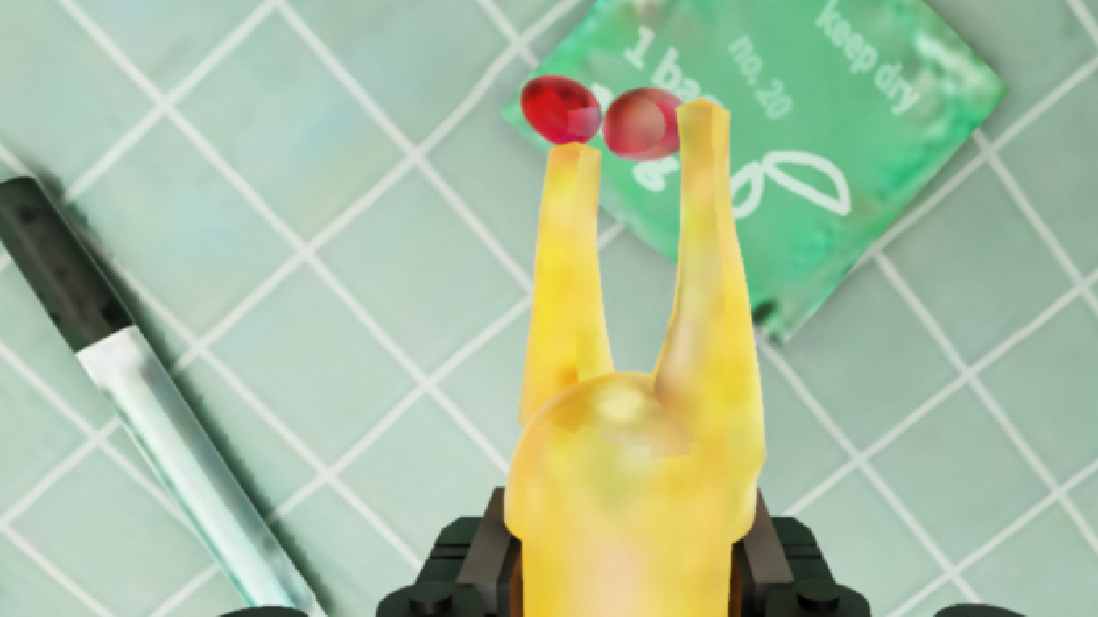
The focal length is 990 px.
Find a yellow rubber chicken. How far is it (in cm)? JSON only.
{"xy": [645, 577], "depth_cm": 12.7}
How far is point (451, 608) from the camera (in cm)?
11.2
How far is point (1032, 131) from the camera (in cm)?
25.9
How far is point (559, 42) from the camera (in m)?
0.246
